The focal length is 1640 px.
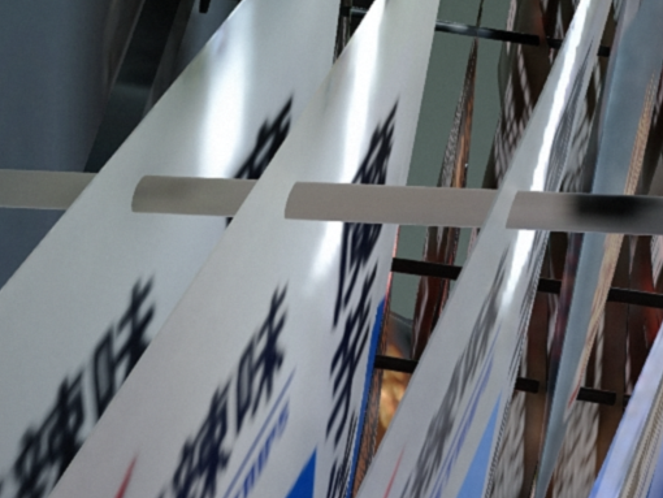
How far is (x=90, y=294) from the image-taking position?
0.232 metres

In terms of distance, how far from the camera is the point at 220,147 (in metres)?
0.268

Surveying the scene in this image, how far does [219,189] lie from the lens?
235 mm

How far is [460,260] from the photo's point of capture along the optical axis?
139.9 centimetres

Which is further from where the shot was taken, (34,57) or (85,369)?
(34,57)

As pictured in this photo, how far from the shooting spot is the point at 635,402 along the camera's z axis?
0.919 ft

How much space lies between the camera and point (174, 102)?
240 mm

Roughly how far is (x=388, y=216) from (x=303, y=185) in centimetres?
1.3

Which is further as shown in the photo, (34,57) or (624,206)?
(34,57)

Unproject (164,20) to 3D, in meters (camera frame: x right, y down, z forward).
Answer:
(-0.071, -0.098, 0.705)

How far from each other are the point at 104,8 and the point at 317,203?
16.46 inches

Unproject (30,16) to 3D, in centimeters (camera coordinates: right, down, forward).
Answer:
(-9.2, -7.1, 50.2)

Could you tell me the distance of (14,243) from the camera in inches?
20.93

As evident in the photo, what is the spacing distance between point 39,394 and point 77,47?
37.7cm

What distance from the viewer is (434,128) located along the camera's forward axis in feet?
4.304

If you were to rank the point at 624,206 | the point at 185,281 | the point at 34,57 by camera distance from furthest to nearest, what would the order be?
the point at 34,57
the point at 185,281
the point at 624,206

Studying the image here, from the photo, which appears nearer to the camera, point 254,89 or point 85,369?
point 85,369

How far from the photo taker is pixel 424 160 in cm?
133.4

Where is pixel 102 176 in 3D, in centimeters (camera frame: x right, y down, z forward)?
(-3.1, -1.0, 22.2)

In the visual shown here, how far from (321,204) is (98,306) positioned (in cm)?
3.6

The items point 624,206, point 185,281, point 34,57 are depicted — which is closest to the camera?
point 624,206

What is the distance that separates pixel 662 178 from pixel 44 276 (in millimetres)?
1148
